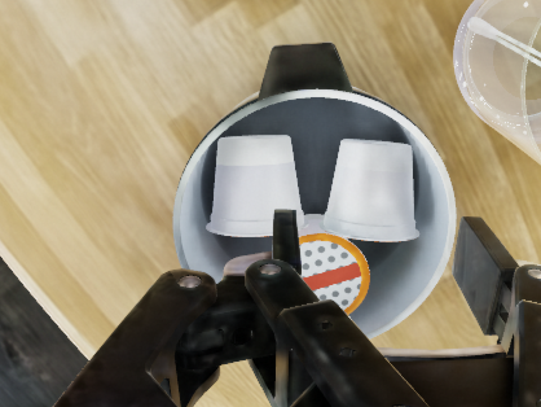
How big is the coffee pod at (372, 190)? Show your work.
Physical size ≈ 3.9 cm
Opposite edges: (331, 187), (412, 193)
Apparent size = √((412 − 331)² + (193 − 187)²) = 81 px
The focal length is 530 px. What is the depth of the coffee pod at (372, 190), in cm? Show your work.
Distance = focal length × physical size / apparent size = 530 × 3.9 / 81 = 25.5 cm
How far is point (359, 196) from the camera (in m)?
0.243
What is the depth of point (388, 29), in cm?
25.1
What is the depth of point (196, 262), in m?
0.250
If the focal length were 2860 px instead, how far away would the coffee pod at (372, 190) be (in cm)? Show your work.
Distance = focal length × physical size / apparent size = 2860 × 3.9 / 81 = 137.7 cm
